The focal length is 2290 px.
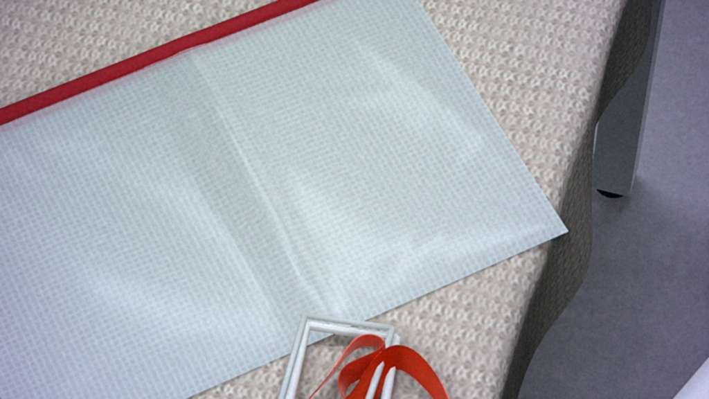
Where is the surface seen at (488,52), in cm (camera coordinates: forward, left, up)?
(135.0, -7.9, 8.7)

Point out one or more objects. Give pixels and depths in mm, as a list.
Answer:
- orange lanyard (409, 361): 1211 mm

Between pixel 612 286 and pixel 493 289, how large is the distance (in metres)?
0.916

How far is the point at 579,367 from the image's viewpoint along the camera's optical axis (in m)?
2.099

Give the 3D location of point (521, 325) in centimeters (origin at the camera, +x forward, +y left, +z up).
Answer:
(124.9, -9.1, -6.9)

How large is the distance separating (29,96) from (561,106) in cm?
31.0

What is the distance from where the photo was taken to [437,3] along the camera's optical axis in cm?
137.2

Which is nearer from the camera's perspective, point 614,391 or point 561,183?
point 561,183

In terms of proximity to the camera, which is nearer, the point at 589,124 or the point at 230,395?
the point at 230,395

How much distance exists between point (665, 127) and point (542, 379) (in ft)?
1.049

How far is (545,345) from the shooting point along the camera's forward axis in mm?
2113

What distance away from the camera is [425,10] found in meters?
1.369

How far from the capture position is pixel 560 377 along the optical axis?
2.093 m

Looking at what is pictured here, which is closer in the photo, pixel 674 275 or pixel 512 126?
pixel 512 126

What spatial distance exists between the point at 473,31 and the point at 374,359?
0.250m

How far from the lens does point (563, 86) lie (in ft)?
4.379

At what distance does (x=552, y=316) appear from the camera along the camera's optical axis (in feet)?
4.449

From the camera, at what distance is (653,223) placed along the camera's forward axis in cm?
219.4
